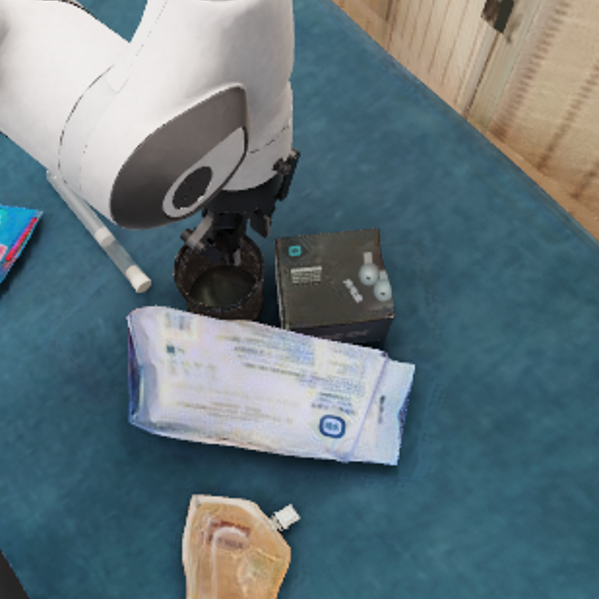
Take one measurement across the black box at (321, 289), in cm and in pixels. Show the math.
Actual span ≈ 11.0 cm
Edges: (277, 294), (389, 283)
Apparent span = √((389 - 277)² + (294 - 283)²) = 113 px
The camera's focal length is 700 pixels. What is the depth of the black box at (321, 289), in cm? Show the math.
Depth = focal length · actual span / apparent span = 700 · 11.0 / 113 = 68.1 cm
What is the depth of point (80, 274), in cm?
80.8
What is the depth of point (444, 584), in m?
0.663
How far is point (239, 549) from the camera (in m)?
0.671
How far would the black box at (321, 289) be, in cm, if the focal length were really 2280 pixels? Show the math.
Depth = focal length · actual span / apparent span = 2280 · 11.0 / 113 = 221.9 cm
